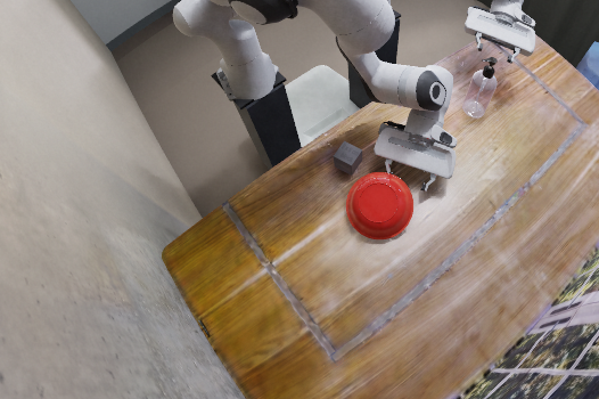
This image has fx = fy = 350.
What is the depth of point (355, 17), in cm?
47.9
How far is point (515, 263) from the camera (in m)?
0.771
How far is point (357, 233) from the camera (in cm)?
84.8
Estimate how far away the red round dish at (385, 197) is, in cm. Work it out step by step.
Physical span ≈ 15.9 cm
Opposite edges: (379, 172), (379, 239)
Span in pixels = 239 − 172 = 67 px
Depth = focal length × physical span / span in pixels = 350 × 15.9 / 67 = 83.1 cm
